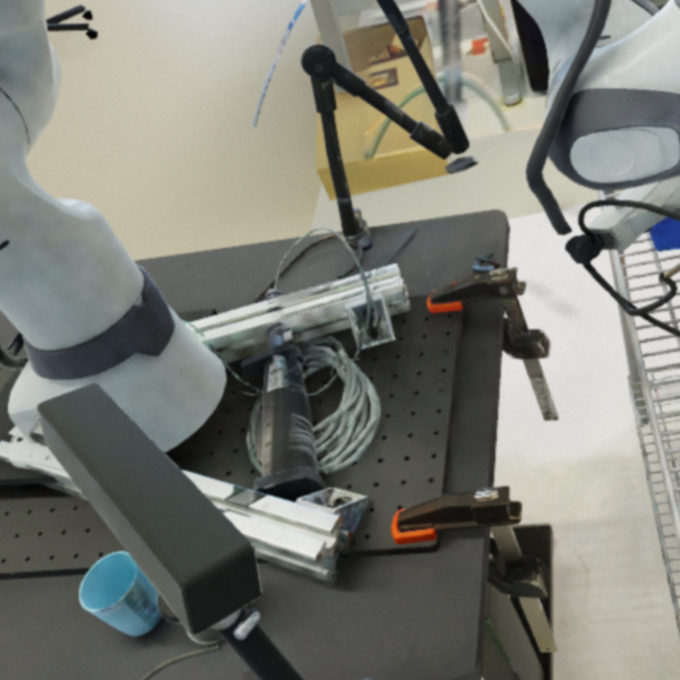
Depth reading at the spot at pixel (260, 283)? 1042 mm
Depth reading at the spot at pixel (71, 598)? 804 mm
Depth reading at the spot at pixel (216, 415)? 887 mm
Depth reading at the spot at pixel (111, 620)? 716 mm
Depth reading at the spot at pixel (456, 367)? 824 mm
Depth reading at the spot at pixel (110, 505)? 405 mm
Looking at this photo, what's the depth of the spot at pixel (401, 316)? 896 mm
